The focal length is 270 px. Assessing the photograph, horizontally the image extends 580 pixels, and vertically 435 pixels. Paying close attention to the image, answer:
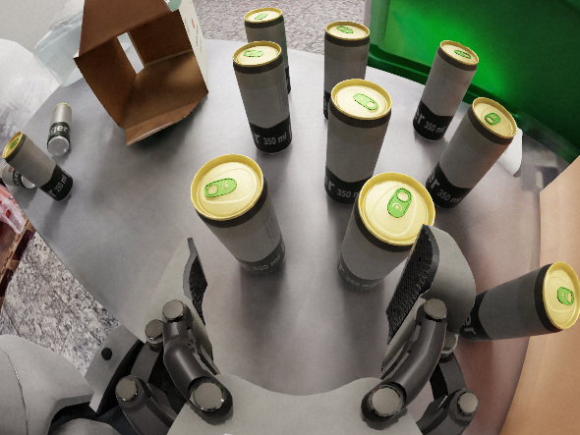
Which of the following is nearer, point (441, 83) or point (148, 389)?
point (148, 389)

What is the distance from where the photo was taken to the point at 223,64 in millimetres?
507

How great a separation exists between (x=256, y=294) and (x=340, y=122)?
20.6cm

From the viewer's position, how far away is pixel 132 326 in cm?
29.4

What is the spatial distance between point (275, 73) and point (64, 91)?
0.807 m

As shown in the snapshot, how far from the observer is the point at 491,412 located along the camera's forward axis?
0.688 feet

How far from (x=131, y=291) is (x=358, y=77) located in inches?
16.14

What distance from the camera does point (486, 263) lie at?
0.293 meters

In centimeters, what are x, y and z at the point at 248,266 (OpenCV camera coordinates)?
(-4.4, 5.1, 27.9)

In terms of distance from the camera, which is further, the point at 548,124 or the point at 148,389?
the point at 548,124

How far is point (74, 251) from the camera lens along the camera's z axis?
13.66 inches

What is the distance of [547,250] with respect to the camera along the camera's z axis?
269 mm

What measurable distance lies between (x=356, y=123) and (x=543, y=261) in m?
0.346

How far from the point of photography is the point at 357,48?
272 millimetres

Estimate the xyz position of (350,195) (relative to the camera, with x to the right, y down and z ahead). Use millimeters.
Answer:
(71, -26, 315)

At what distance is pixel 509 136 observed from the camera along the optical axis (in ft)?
0.623

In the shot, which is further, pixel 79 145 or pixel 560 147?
pixel 560 147
